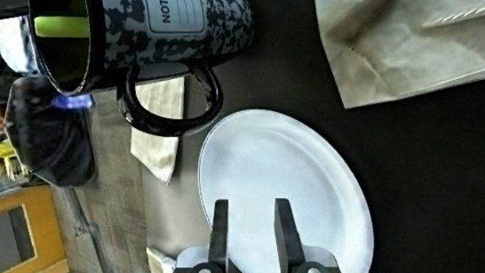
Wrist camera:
If the gripper moves 10 cm in the direction it points, is it still short of the yellow green highlighter seen at <44, 28>, or not? Answer: No.
If the gripper moves 20 cm in the direction it points, is it still short of the point at <350, 21>, or not? Answer: No.
If the gripper moves 12 cm in the direction it points, is it still short of the point at <47, 70>, or not? Answer: No.
Need the left-right offset of the yellow green highlighter seen at <44, 28> wrt the fingertips. Report lengths in centimeters. Answer: Left: 13.1 cm.
Move the jaws to point at the point at <350, 21>: how far each way (centimeters)? Answer: Right: 7.2 cm, up: 8.7 cm.
In this wrist-cam shot, is the point at <47, 70> on the left or the right side of the fingers? Answer: Left.
How far should the fingers shift up or down, in the wrist frame, to be in line with the yellow green highlighter seen at <44, 28> (centimeters)? Answer: Up: 8.4 cm.
